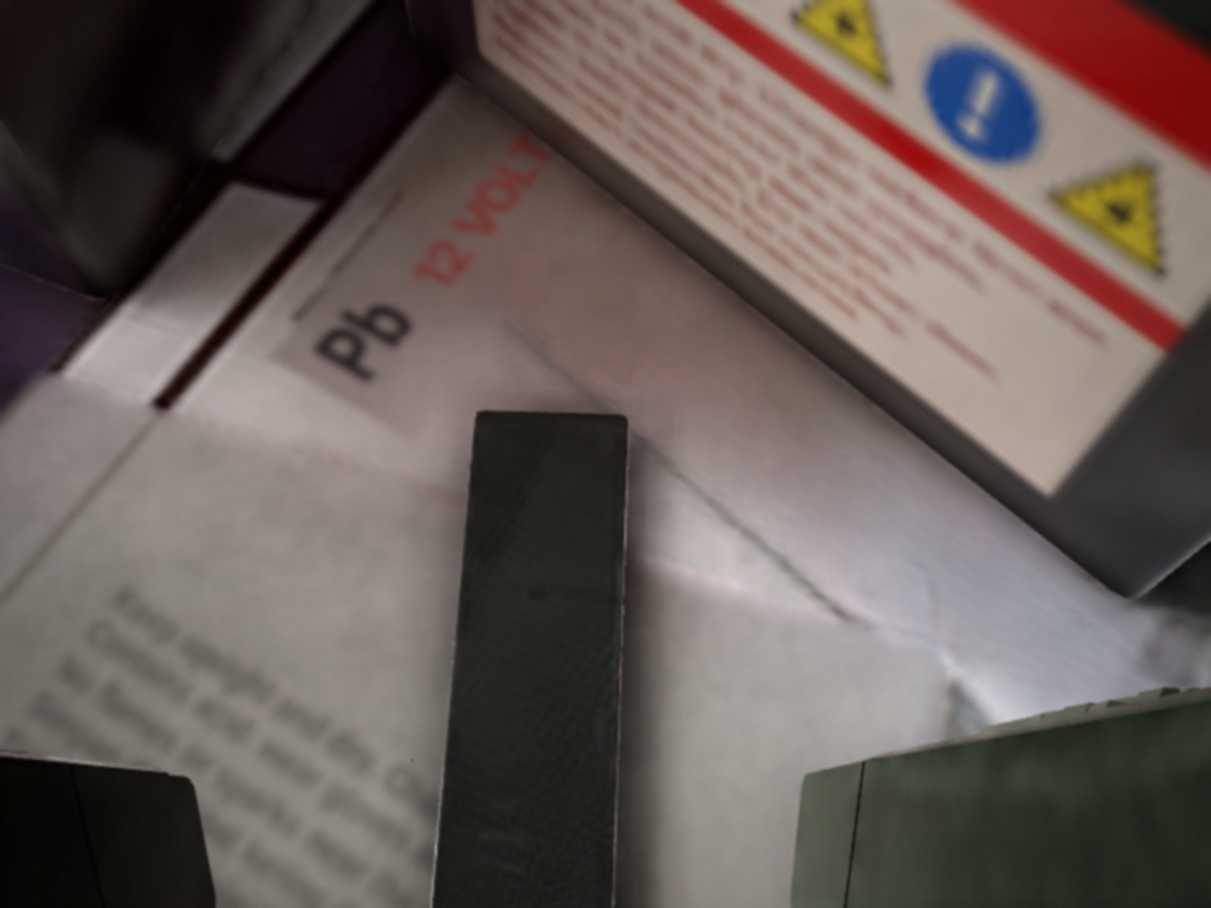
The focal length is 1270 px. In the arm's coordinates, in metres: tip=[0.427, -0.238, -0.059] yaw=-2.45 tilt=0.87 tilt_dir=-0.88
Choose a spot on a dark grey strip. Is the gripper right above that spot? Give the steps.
Dark grey strip: at (540, 513)
Going straight down, the gripper lands at: (530, 835)
Error right in the image ≈ 0.001 m
Error up in the image ≈ 0.032 m
Image right, in the arm's axes = (cos(yaw), sin(yaw)) = (cos(-2.45), sin(-2.45)) = (-0.770, -0.638)
Image up, in the arm's axes = (-sin(yaw), cos(yaw)) = (0.638, -0.770)
Move = error right × image right + error up × image up = 0.001 × (-0.770, -0.638) + 0.032 × (0.638, -0.770) = (0.020, -0.025) m
New position = tip + move = (0.427, -0.238) + (0.020, -0.025) = (0.447, -0.263) m
Length of the move = √(0.020² + (-0.025)²) = 0.032 m
Lined up (within 0.02 m)? 0.032 ≥ 0.02, so no
